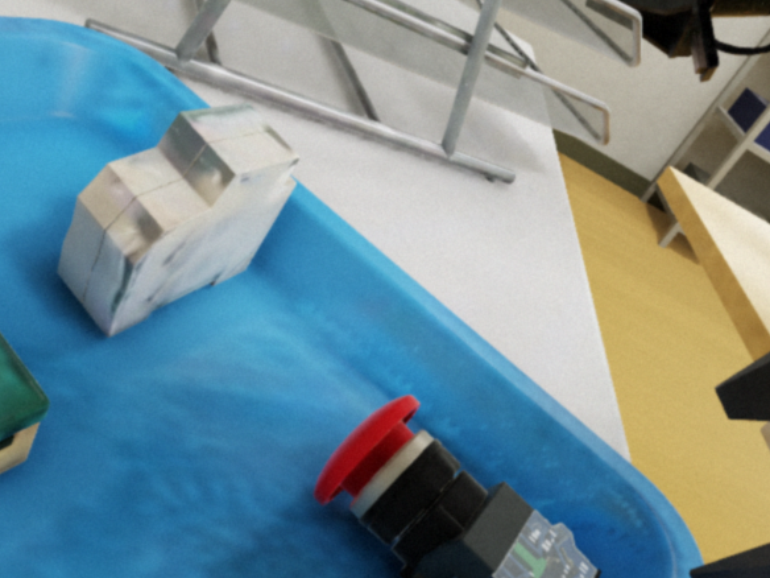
what is distance of the white circuit breaker near (223, 203) to the camera
Answer:
22.2 cm
narrower than 3 cm, the white circuit breaker near (223, 203)?
Answer:
no
